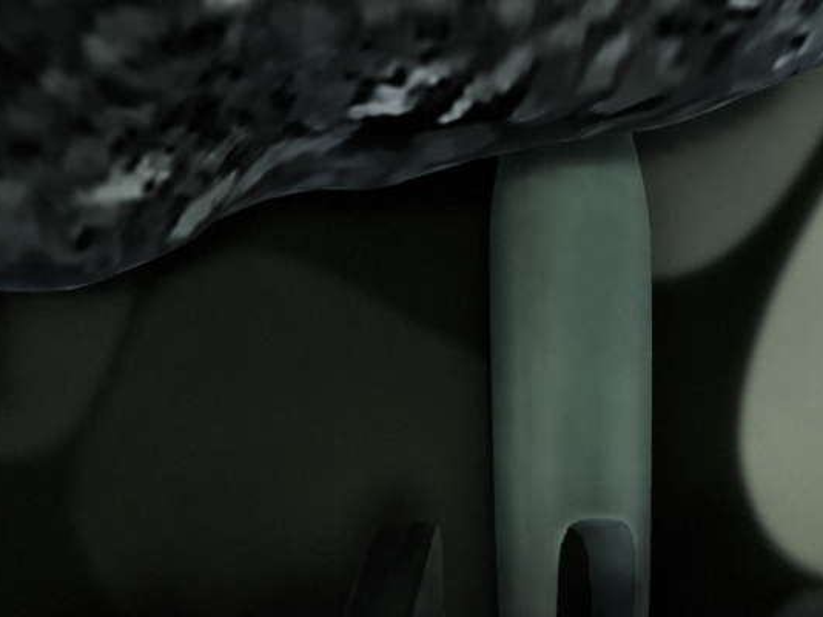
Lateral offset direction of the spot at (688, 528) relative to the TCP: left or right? Right.
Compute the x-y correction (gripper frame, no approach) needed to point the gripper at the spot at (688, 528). Right: 1.0 centimetres, down: 1.7 centimetres.
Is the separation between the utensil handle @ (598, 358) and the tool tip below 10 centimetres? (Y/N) Y.
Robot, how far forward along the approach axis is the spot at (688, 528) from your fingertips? Approximately 5.0 centimetres.
